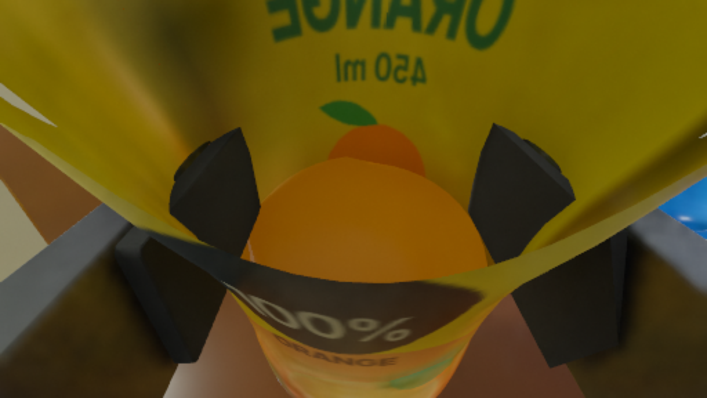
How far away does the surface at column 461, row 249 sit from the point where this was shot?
3.1 in
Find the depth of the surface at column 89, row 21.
1.5 in
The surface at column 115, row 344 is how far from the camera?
1.4 in
